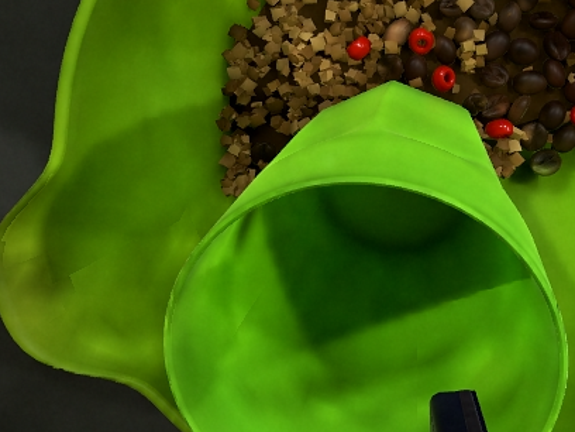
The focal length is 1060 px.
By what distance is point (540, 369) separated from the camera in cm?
23.4

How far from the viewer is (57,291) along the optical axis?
0.28 meters

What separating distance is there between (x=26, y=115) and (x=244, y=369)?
13.5cm

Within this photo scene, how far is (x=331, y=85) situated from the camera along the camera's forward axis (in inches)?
12.48

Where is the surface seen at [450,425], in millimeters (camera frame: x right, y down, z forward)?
(23, 29, 147)

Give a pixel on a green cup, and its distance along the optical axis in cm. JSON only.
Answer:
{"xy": [436, 294], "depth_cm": 30.6}

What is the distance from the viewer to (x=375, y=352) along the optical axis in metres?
0.29

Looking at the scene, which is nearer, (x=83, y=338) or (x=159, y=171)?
(x=83, y=338)

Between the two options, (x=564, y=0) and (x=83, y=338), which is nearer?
(x=83, y=338)

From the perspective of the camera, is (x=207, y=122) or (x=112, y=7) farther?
(x=207, y=122)

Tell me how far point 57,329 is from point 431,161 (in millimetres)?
111

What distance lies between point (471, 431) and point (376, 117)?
12.5 cm

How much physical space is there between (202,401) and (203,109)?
10.9cm

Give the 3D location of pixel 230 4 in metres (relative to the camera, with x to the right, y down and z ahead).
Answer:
(-0.017, -0.061, 0.312)

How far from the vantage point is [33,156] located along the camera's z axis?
354 mm

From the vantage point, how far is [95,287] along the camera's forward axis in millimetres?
286

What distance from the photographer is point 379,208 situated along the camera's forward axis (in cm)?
32.5

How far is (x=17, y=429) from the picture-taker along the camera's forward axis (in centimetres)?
37.7
